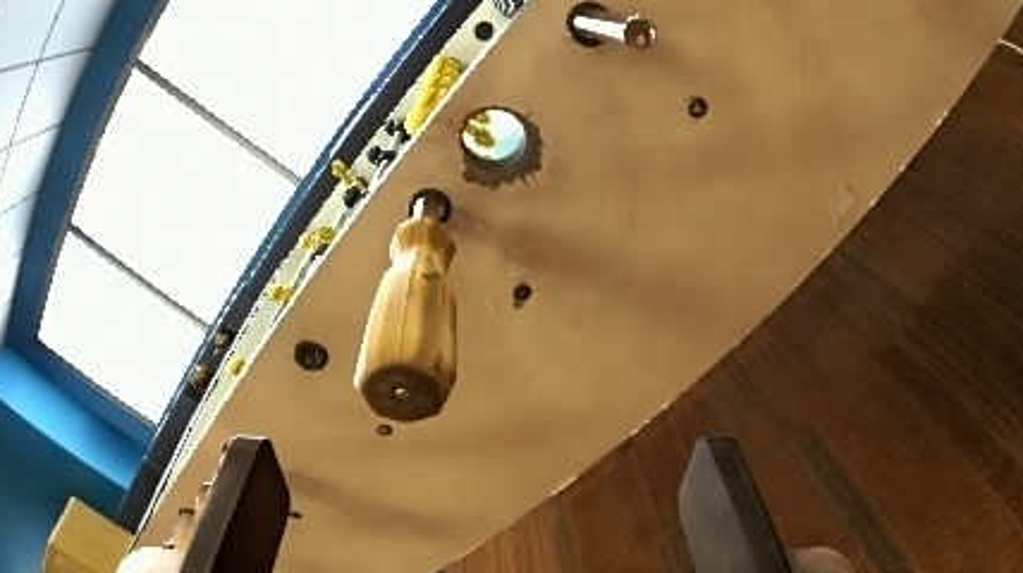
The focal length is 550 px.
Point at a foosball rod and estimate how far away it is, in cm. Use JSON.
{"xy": [407, 328], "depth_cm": 19.1}
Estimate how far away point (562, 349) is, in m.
0.394
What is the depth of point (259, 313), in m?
0.927
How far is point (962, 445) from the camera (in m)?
0.559
